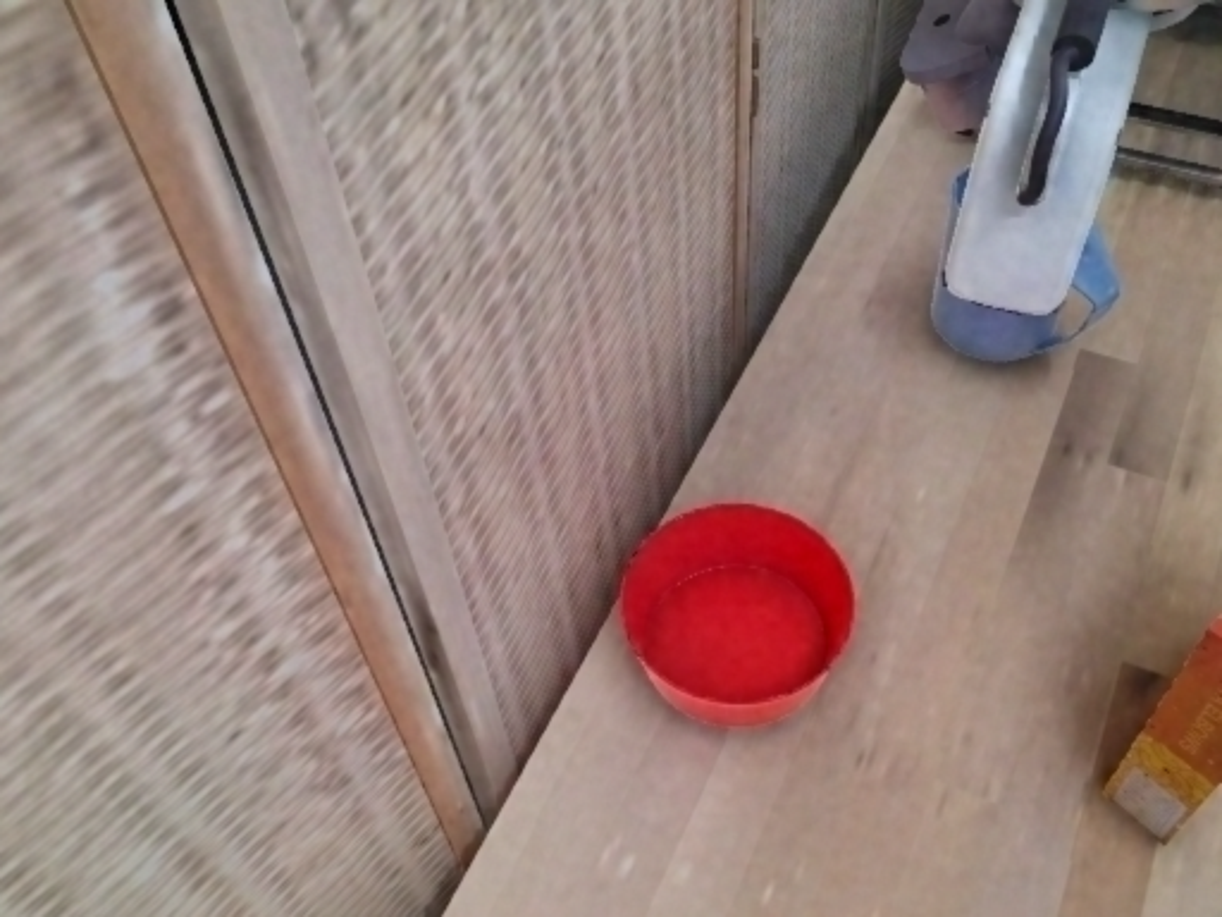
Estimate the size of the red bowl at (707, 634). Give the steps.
Actual size ≈ 11.9 cm
Opposite edges: (656, 529), (817, 689)
Size in pixels = sqrt((817 - 656)^2 + (689 - 529)^2) = 227 px
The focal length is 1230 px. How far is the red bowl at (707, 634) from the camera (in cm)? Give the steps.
Depth = focal length * actual size / size in pixels = 1230 * 11.9 / 227 = 64.5 cm
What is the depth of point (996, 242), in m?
0.355
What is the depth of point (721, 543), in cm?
66.5
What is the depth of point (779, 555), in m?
0.660
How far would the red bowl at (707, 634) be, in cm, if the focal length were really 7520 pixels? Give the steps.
Depth = focal length * actual size / size in pixels = 7520 * 11.9 / 227 = 394.2 cm
